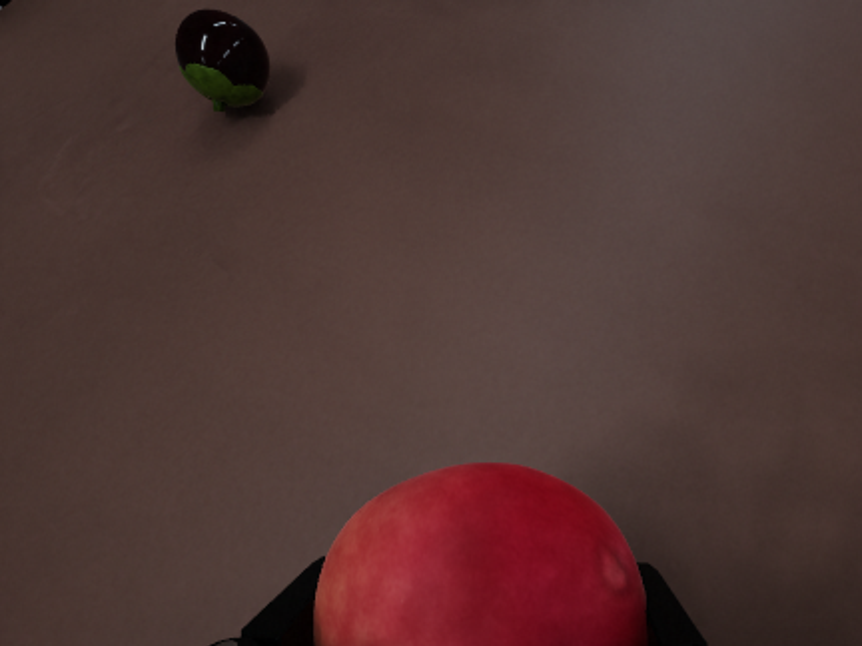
[request] How much up or down, in tool terms, separates the jaws' aim from the dark round fruit near (x=238, y=56) (inches)? Round it. Say it as you would aloud.
[reply] ten inches up
[request] Measured only along the gripper's pointing direction, how far away from the fingertips is the dark round fruit near (x=238, y=56) (inches)? Round it. Say it as you would aloud.
[reply] nine inches
[request] With respect to the gripper, is the dark round fruit near (x=238, y=56) located on the left or on the right?
[reply] left
